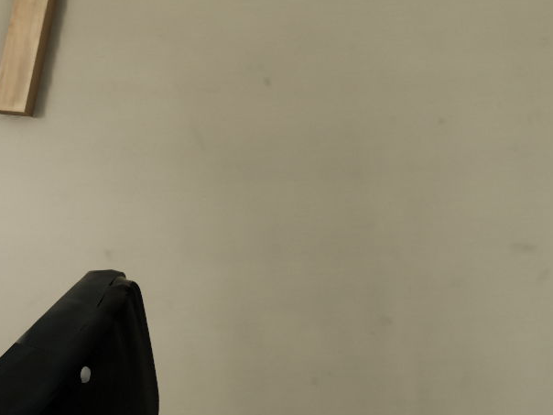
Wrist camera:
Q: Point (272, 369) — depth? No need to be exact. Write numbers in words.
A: Thirty-one centimetres.
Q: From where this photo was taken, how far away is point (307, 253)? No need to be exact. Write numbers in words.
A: Thirty-two centimetres.
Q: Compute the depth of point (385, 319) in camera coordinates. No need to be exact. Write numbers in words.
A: Thirty centimetres.
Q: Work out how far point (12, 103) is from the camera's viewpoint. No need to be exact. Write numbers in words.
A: Thirty-five centimetres.
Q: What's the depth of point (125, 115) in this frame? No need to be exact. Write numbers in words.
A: Thirty-five centimetres.
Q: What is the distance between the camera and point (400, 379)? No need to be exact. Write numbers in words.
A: Thirty centimetres.
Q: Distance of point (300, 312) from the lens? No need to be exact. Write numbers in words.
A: Thirty-one centimetres.
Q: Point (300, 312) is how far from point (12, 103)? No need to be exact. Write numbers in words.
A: Seventeen centimetres.
